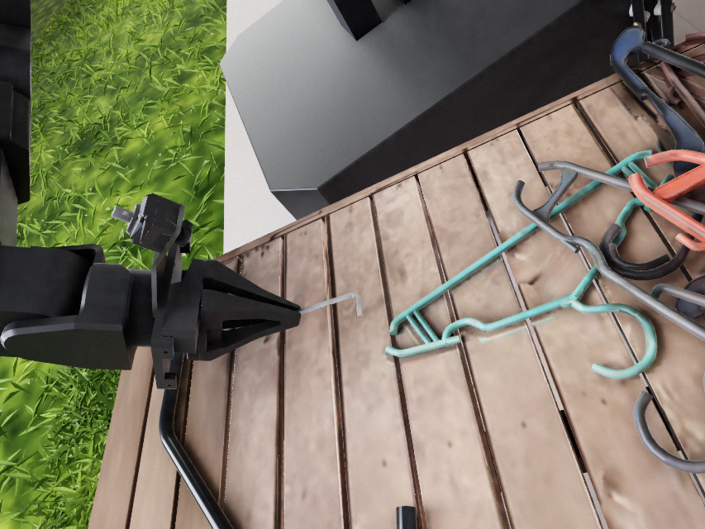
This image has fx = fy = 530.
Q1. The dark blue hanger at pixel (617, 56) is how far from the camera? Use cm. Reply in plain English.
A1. Somewhere near 43.7 centimetres.

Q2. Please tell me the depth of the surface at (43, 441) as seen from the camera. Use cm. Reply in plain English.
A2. Depth: 127.9 centimetres.

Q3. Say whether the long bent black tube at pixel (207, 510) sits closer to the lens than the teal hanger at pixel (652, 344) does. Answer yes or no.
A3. no

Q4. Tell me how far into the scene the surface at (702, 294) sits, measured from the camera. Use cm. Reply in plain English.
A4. The surface at (702, 294) sits about 31.0 centimetres away.

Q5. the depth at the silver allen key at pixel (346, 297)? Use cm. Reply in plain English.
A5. Roughly 40.1 centimetres.

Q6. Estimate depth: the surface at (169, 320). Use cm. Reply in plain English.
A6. The depth is 35.3 centimetres.

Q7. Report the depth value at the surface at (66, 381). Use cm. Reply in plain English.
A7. About 129.9 centimetres.

